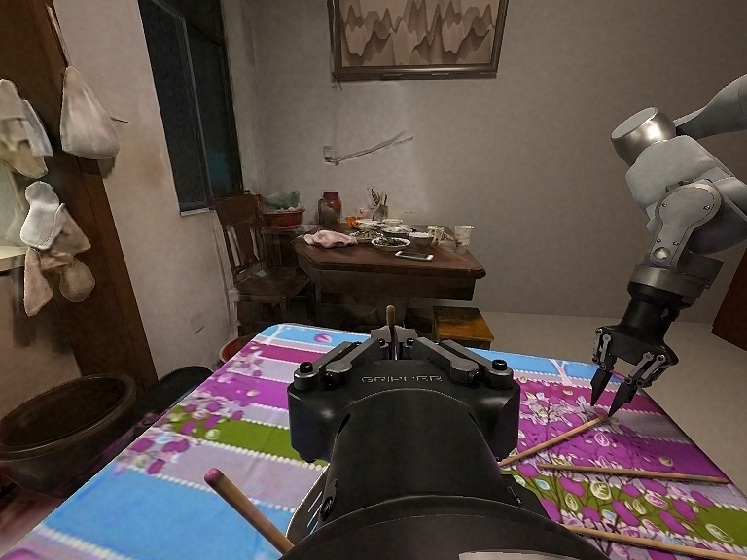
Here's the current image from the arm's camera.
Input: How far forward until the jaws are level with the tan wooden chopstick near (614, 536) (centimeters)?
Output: approx. 4.5 cm
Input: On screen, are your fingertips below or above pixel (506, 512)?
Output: above
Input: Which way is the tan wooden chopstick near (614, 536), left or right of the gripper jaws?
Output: right
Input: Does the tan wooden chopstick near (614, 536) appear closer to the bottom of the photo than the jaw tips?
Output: yes
